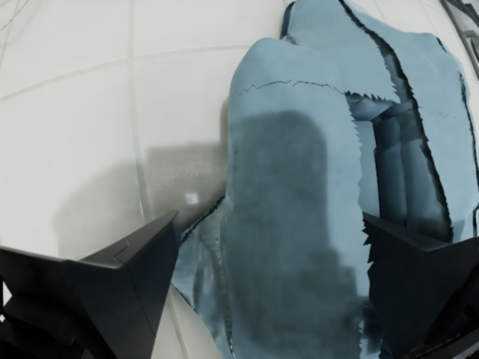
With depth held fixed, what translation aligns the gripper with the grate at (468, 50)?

right by 14.5 inches, up by 6.8 inches

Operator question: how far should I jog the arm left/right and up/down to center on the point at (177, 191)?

left by 1.6 inches, up by 0.3 inches

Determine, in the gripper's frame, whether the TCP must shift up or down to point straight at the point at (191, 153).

up

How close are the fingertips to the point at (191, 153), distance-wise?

2.0 inches

